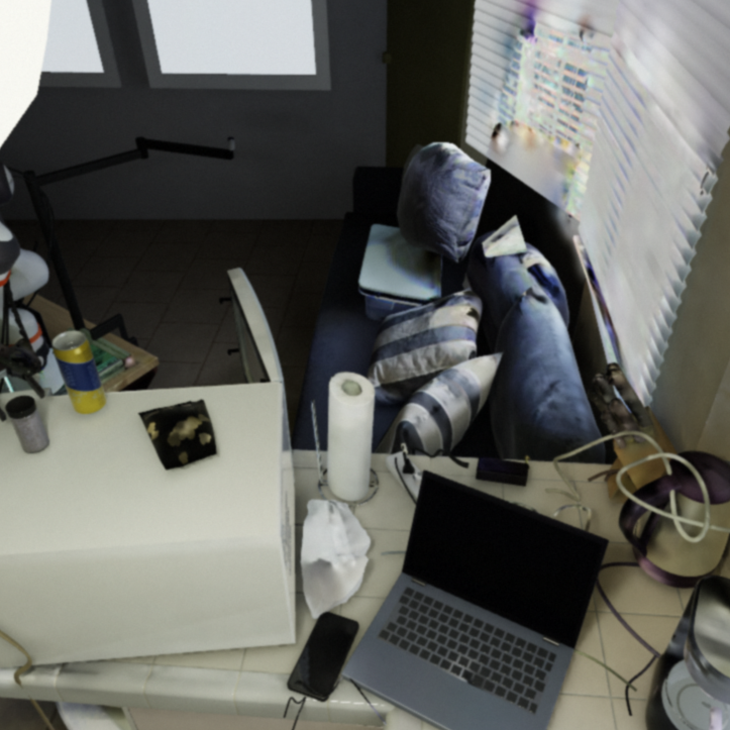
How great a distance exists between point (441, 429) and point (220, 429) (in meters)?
0.821

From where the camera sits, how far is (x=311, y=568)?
1.328 meters

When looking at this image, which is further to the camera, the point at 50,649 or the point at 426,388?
the point at 426,388

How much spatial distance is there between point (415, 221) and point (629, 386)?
4.963ft

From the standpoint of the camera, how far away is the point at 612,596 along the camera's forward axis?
1.323 m

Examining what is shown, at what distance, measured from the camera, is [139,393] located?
1.322 meters

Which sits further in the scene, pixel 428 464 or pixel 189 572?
pixel 428 464

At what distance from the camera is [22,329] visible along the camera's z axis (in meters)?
1.407

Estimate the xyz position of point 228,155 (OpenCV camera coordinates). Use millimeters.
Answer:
(-380, -583, 2044)

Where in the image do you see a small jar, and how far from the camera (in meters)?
(23, 428), 1.169 meters

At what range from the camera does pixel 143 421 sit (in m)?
1.246

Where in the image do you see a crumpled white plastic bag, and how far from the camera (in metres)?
(332, 563), 1.334 metres

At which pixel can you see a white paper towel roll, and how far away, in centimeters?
(356, 396), 134.3 centimeters

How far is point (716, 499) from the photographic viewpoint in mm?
1203

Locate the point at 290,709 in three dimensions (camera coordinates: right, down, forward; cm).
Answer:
(-12.3, 56.5, 119.7)

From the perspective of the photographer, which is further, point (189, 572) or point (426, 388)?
point (426, 388)

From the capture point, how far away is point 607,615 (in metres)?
1.294

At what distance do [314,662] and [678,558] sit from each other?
25.87 inches

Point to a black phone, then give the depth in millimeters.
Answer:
(322, 652), 1239 millimeters

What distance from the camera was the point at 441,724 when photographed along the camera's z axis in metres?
1.134

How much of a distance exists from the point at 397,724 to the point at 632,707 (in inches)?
14.89

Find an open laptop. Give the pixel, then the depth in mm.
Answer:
(479, 611), 1289 mm
